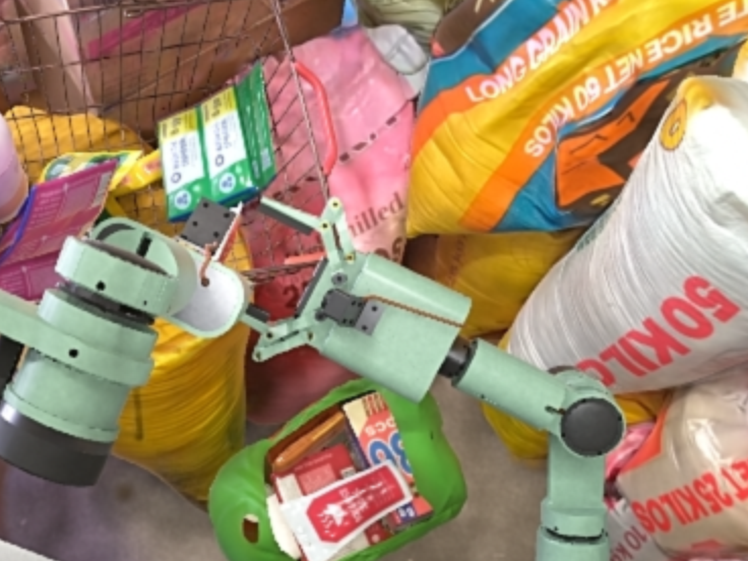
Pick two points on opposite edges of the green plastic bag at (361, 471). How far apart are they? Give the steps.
Real size ≈ 30.9 cm
Edges: (219, 548), (442, 428)
Size in pixels = √((442 - 219)² + (548 - 428)²) = 253 px
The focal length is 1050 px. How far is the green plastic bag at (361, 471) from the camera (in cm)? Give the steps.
Distance from the camera = focal length × real size / size in pixels = 1050 × 30.9 / 253 = 128.2 cm
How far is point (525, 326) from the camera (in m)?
1.34
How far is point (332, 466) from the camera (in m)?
1.34
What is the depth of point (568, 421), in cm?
87.2
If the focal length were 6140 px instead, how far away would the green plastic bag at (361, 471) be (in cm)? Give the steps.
Distance from the camera = focal length × real size / size in pixels = 6140 × 30.9 / 253 = 749.9 cm
